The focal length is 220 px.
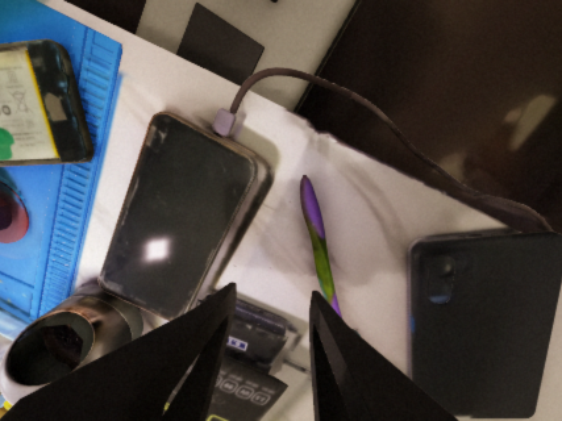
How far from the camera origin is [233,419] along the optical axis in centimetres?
17.7

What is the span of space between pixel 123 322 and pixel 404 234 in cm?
23.3

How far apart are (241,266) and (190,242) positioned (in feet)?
0.146

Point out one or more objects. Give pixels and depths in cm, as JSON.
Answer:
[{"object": "opened black phone", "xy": [8, 132], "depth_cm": 14.7}, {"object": "hollow metallic cylinder", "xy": [30, 371], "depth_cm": 16.3}]

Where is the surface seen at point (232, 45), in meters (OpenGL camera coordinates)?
(-0.128, 0.427, -0.565)

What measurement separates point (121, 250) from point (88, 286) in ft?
0.220

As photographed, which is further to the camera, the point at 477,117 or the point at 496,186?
the point at 496,186

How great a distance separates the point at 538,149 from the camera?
0.778 meters

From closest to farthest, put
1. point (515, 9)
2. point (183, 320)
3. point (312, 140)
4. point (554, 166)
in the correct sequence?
1. point (183, 320)
2. point (312, 140)
3. point (515, 9)
4. point (554, 166)

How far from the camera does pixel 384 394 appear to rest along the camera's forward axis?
46 mm

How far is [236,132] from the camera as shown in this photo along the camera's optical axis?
0.150m

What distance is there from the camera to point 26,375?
16.1 centimetres

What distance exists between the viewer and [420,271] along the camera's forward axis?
0.158m

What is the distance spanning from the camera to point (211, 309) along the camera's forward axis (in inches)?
2.98

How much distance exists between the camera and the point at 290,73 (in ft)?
0.498

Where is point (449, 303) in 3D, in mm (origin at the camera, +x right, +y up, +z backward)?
(123, -68, -164)

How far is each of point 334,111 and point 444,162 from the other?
1.437 ft

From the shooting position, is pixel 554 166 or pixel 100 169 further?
pixel 554 166
